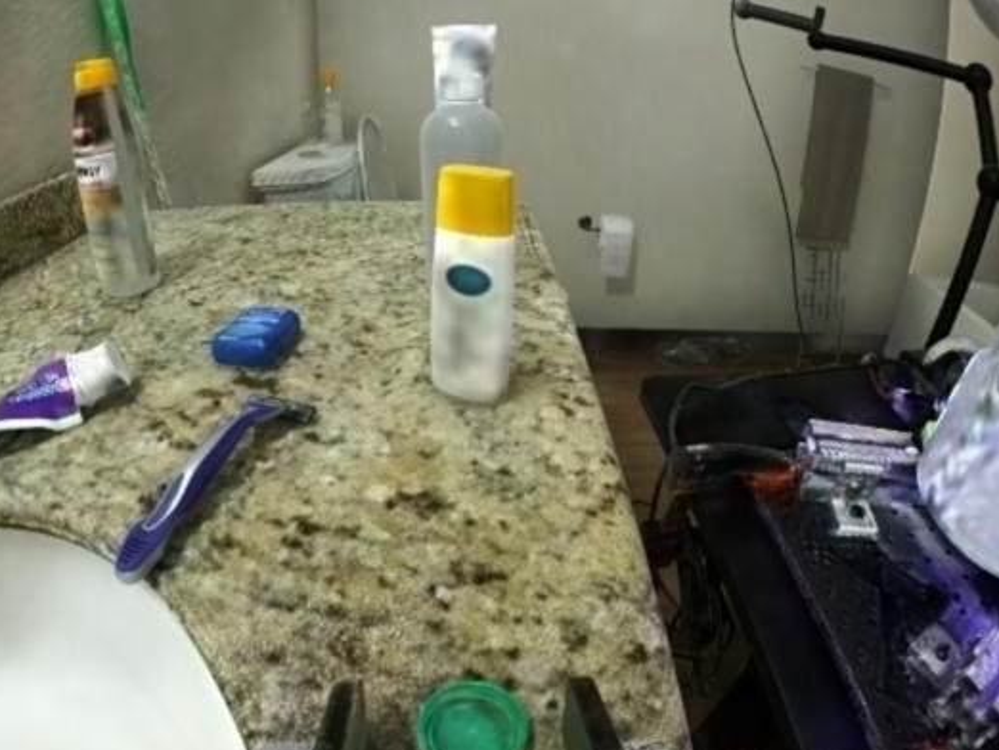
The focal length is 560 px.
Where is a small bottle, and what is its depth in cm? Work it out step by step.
Location: (479, 343)
Opposite edges: (432, 314), (512, 316)
Apparent size = √((512 − 432)² + (316 − 314)²) = 80 px
True size ≈ 4.0 cm
Depth = focal length × true size ÷ apparent size = 560 × 4.0 ÷ 80 = 28.0 cm
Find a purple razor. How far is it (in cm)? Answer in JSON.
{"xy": [194, 469], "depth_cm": 20.6}
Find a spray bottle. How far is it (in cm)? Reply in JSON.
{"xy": [113, 194], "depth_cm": 36.9}
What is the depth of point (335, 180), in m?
1.205
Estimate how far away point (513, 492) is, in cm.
22.6
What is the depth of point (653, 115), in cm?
162.4
